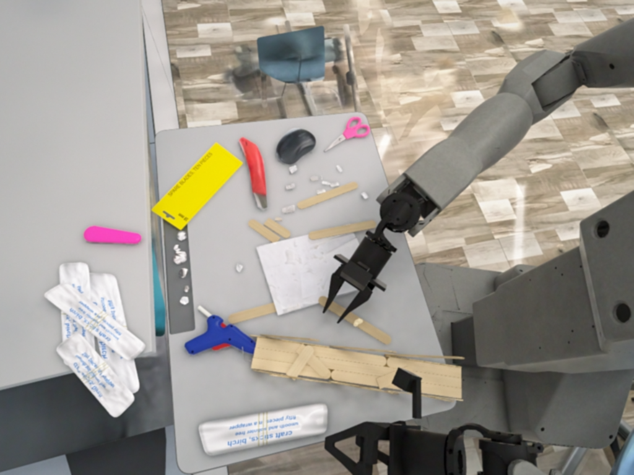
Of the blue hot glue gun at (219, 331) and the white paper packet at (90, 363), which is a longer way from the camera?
the blue hot glue gun
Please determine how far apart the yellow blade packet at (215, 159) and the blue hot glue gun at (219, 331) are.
15.4 inches
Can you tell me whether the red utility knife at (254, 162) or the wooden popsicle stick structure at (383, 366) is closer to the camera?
the wooden popsicle stick structure
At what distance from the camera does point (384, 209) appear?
24.0 inches
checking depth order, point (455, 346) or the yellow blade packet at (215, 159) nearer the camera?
the yellow blade packet at (215, 159)
